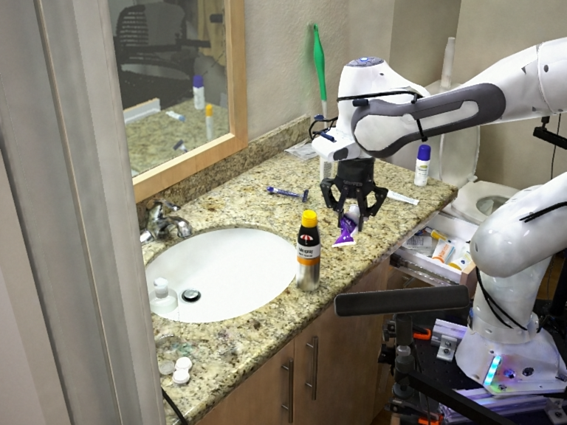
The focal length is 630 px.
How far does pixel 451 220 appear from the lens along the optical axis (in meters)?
1.84

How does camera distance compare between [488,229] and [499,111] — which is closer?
[499,111]

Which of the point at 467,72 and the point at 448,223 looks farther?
the point at 467,72

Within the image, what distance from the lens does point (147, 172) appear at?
1.62 metres

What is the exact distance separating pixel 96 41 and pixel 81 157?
0.413ft

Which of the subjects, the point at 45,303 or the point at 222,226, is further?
the point at 222,226

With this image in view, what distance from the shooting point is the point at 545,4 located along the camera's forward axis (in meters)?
2.57

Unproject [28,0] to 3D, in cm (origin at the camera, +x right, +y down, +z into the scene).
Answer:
(-24.2, -20.1, 59.9)

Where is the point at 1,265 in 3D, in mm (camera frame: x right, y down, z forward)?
(-301, 56, 674)

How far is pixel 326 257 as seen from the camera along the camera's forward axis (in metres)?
1.56

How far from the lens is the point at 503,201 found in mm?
2716

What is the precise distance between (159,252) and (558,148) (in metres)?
1.97

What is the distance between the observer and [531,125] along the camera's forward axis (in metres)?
2.81

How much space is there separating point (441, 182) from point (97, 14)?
1.40 m

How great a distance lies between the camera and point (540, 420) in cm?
126.4

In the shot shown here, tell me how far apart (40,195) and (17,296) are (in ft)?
0.39

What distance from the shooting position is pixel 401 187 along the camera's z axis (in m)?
1.86
